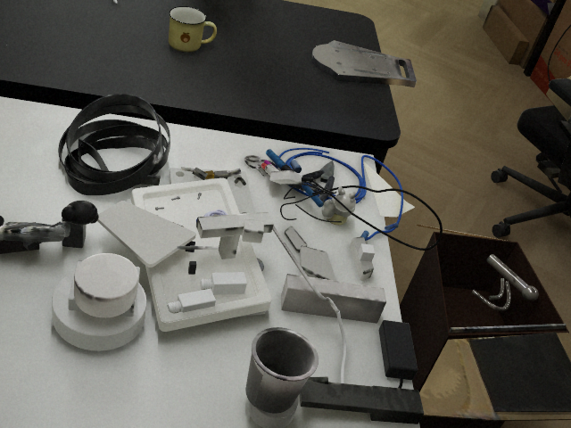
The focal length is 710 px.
Q: Estimate the distance between the camera and the spot at pixel (140, 87). Tell me briefly.
A: 1.67 m from the camera.
Q: Which is farther away in this picture, the spot at pixel (70, 69) or the coiled black strip at (142, 171)? Tell me briefly.
A: I'd go with the spot at pixel (70, 69).
Q: Estimate the camera's range to the spot at pixel (339, 39). Tell me briefly.
A: I'd say 2.07 m.
Q: Estimate depth: the spot at pixel (308, 387). Tell me briefly.
A: 1.11 m or so.
Q: Range to the yellow mug at (183, 26)? Tell me briefly.
A: Looks like 1.78 m.
Q: Which is at a greater distance from the camera, the spot at pixel (402, 381) or the metal plate at (362, 68)? Tell me briefly.
A: The metal plate at (362, 68) sits farther back.
Q: quick q: the spot at pixel (377, 277) farther from cam than the spot at pixel (143, 15)?
A: No.
Q: What is the Euclidean distance between the yellow mug at (183, 26) and the spot at pixel (70, 69)? Tell me briefly.
A: Approximately 0.31 m.
